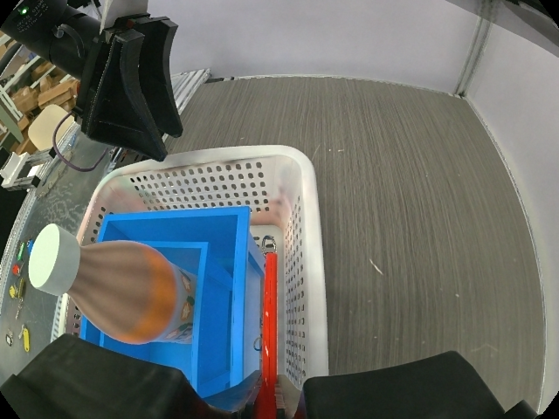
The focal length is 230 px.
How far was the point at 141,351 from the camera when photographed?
0.649 feet

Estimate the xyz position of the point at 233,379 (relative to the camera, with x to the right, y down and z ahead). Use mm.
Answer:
(-31, 114, 123)

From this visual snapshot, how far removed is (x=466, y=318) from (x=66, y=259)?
0.378 metres

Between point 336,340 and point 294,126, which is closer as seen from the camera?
point 336,340

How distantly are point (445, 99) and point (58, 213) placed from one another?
94.6cm

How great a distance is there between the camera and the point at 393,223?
275 millimetres

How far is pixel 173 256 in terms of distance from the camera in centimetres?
20.9

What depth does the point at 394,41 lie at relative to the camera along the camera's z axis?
1.358 ft

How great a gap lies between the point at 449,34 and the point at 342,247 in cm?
60.4

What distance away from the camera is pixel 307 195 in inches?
7.32

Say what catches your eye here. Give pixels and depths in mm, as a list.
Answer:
- juice bottle [127, 310]: 107 mm
- white plastic basket [280, 175]: 229 mm

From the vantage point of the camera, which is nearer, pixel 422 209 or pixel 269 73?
pixel 422 209

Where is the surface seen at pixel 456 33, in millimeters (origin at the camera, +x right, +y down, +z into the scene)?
(446, -443, 331)

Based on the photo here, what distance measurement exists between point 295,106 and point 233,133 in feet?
0.432

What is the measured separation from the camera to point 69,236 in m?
0.084

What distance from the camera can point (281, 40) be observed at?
1.540ft

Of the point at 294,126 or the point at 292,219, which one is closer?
the point at 292,219

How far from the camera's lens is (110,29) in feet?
0.303
